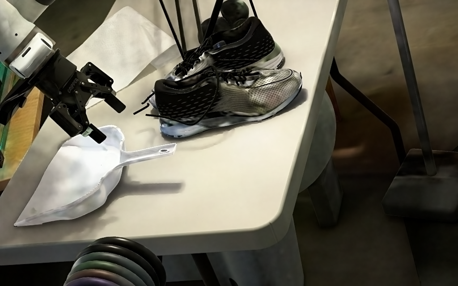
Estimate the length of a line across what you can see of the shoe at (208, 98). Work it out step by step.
Actual size: about 28.1 cm
Opposite edges: (157, 109), (301, 79)
Size in the image = sqrt((301 - 157)^2 + (109 - 79)^2) = 147 px
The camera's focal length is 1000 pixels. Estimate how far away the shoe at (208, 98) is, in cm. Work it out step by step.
Depth = focal length * actual size / size in the image = 1000 * 28.1 / 147 = 191.2 cm
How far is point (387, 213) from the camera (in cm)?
285.0
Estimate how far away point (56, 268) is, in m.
3.15
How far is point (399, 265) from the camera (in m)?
2.71
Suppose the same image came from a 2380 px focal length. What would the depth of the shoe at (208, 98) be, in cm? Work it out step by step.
Depth = focal length * actual size / size in the image = 2380 * 28.1 / 147 = 455.0 cm
